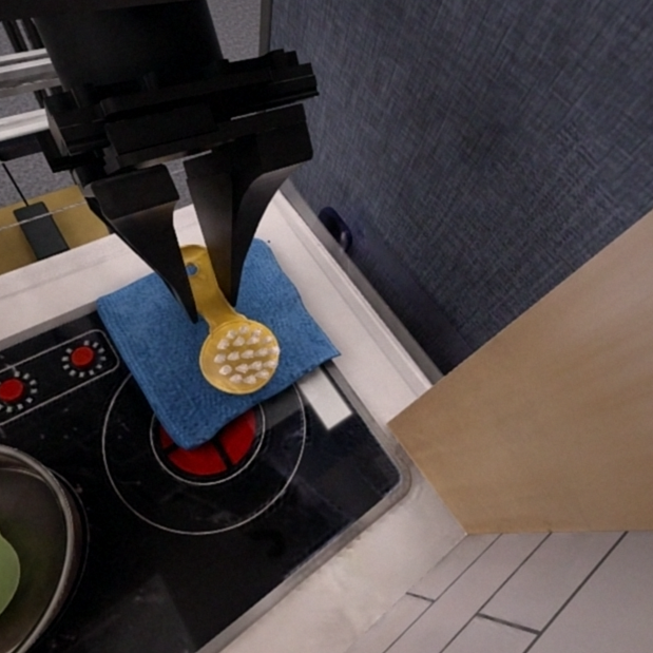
Which of these two is further from the camera: point (523, 405), point (420, 107)?

point (420, 107)

What's nearer the camera in this picture, point (452, 134) or point (399, 155)?

point (452, 134)

Tell me the distance between the camera and point (97, 559).

~199 millimetres

Quick sanity check: point (442, 208) more than 420 millimetres out from the camera? Write 1 for yes and 0 for no.

0

What's the camera depth reading for point (256, 1)?

~1572 millimetres

Please determine how far apart point (452, 134) and point (420, 107) are.

~31 millimetres

